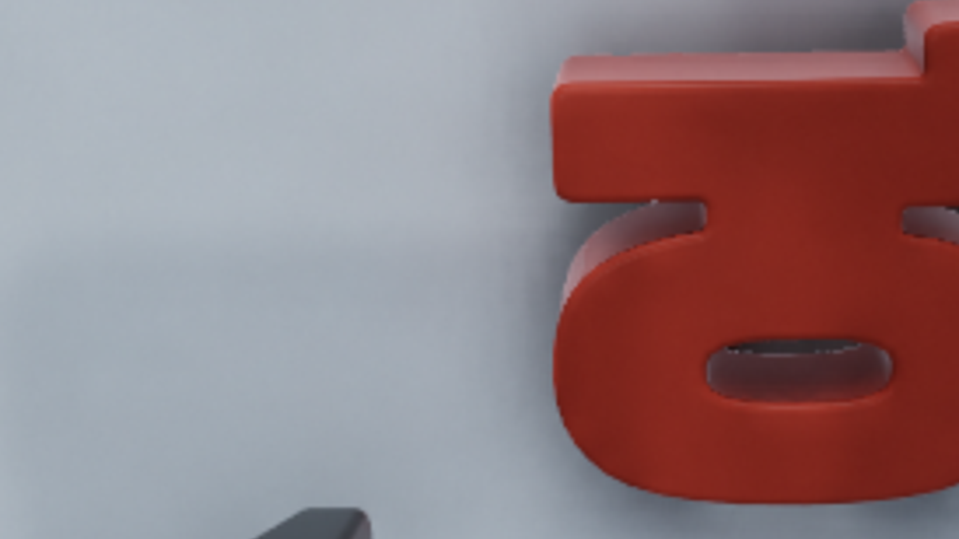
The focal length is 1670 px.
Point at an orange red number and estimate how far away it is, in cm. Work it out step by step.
Location: (939, 400)
Edge pixels: (797, 52), (803, 503)
Size in pixels = √((803 − 797)² + (503 − 52)²) = 451 px
Actual size ≈ 3.6 cm
Distance from the camera = focal length × actual size ÷ size in pixels = 1670 × 3.6 ÷ 451 = 13.3 cm
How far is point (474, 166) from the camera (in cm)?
13.7
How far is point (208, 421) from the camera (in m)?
0.145
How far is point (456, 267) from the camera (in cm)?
14.0
